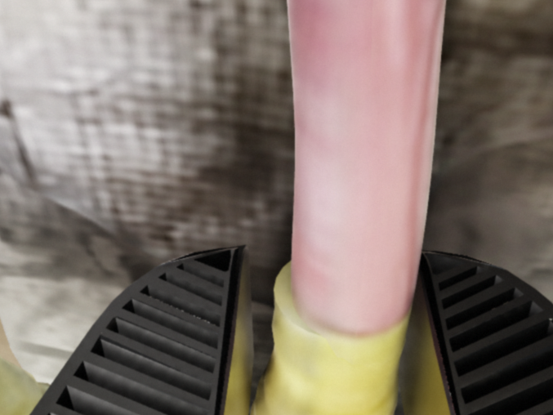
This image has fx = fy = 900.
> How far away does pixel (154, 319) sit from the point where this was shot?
0.104 m
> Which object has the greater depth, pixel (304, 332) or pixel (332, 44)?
pixel (304, 332)
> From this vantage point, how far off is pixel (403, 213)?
0.091 m
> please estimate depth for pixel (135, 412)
0.093 m
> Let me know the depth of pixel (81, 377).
0.098 m
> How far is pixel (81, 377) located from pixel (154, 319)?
0.011 m
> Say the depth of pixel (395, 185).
0.087 m
